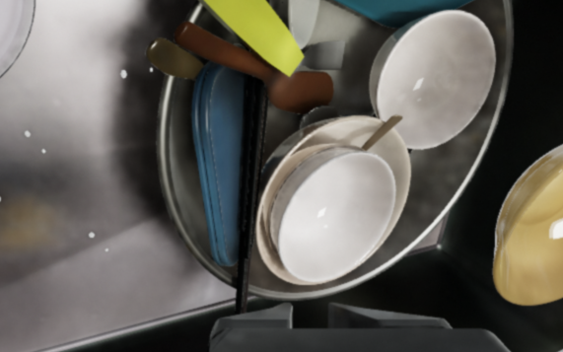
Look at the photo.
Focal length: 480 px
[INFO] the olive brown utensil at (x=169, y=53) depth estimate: 24 cm
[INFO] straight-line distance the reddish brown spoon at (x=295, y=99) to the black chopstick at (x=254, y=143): 6 cm
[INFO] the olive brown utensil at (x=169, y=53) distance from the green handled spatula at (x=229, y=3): 4 cm
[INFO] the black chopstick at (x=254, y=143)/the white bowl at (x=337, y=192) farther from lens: the white bowl
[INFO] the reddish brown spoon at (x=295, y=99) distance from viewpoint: 38 cm
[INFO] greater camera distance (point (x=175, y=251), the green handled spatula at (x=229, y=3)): point (x=175, y=251)
